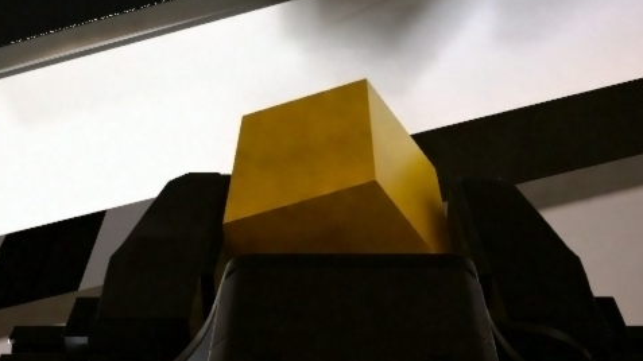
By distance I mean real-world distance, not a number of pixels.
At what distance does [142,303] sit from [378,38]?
103 mm

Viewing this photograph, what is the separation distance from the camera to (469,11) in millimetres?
210

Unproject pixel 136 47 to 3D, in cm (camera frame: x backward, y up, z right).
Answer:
(-21.3, 3.0, -4.2)

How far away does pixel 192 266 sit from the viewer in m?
0.139

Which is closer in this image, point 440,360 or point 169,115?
point 440,360

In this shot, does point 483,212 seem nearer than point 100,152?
Yes

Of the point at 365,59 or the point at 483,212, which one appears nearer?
the point at 483,212

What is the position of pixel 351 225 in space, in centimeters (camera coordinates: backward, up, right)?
(-14.7, -0.7, 0.5)

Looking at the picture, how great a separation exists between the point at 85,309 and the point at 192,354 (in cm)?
3.6

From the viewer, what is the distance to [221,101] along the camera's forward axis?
8.68 inches

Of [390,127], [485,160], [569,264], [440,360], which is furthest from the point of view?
[485,160]

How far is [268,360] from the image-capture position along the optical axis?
0.288 feet

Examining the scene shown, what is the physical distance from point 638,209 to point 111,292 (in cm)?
28.7

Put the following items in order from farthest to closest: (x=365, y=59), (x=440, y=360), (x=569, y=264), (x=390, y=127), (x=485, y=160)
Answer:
(x=485, y=160) → (x=365, y=59) → (x=390, y=127) → (x=569, y=264) → (x=440, y=360)

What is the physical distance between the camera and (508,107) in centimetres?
22.2

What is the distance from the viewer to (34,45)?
0.209 metres

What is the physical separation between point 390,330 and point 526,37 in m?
0.136

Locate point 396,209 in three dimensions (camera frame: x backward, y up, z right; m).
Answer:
(-0.146, -0.005, 0.012)

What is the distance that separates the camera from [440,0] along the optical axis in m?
0.208

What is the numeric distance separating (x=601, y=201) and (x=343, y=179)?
250 mm

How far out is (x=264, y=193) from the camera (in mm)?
151

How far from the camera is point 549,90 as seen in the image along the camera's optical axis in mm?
220
